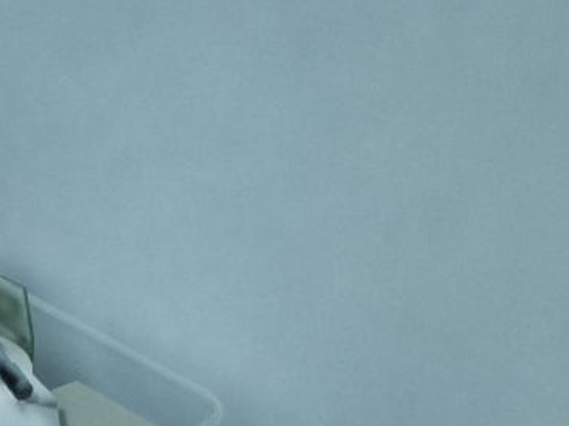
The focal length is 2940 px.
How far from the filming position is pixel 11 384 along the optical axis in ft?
5.843

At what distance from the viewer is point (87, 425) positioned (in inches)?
70.29

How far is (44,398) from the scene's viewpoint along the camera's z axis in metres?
1.788

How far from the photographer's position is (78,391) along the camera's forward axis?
1824 millimetres

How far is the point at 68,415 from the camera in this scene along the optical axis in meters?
1.794

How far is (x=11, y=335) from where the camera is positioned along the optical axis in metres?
1.874

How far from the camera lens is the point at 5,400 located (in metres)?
1.782

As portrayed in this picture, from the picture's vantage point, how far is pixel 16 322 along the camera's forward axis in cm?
186.8

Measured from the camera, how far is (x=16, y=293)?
1860 mm
